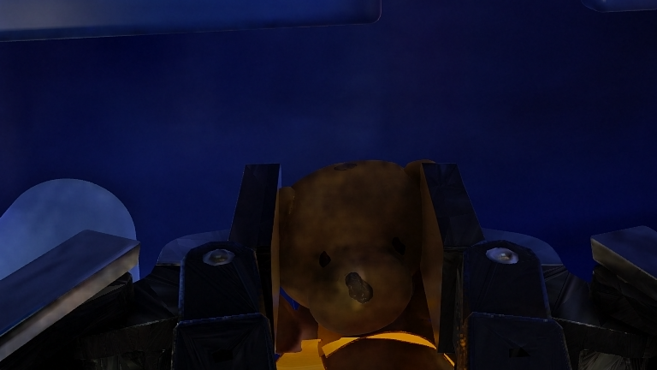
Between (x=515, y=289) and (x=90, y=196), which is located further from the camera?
(x=90, y=196)

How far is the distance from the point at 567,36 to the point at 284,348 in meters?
0.125

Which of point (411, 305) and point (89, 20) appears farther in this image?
point (411, 305)

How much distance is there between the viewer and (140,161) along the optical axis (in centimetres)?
21.0

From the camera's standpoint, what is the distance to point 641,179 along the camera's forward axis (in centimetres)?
24.0

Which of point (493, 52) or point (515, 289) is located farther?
point (493, 52)

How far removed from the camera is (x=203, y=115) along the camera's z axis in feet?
0.682

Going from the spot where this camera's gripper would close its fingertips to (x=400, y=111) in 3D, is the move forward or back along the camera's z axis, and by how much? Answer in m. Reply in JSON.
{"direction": "forward", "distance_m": 0.055}

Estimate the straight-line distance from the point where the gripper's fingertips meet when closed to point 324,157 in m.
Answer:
0.059

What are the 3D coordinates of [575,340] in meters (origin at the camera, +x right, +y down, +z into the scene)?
(0.036, 0.023, 0.111)

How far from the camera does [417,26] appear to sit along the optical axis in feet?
0.681

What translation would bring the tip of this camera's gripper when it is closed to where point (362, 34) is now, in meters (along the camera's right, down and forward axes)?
(0.004, -0.046, 0.044)

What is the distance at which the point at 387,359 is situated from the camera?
0.521 feet

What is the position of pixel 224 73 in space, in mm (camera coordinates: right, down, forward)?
(-28, -30, 204)

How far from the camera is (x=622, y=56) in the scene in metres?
0.222

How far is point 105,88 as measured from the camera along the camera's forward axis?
20.1 cm

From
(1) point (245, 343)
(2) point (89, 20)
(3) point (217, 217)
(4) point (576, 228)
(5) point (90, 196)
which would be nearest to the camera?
(2) point (89, 20)

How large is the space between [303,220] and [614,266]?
61 millimetres

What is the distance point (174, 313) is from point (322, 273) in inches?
1.55

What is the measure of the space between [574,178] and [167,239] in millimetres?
126

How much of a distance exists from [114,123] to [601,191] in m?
0.150

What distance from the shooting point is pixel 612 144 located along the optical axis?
233mm

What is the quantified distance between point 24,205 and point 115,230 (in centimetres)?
2.4

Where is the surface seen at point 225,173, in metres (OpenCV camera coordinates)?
(-0.030, -0.003, 0.216)

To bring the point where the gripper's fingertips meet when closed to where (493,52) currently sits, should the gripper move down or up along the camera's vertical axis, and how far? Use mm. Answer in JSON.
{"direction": "up", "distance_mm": 42}

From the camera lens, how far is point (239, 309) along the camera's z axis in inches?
4.01

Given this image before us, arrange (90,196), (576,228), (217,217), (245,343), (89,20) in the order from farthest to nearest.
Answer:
(576,228) → (217,217) → (90,196) → (245,343) → (89,20)
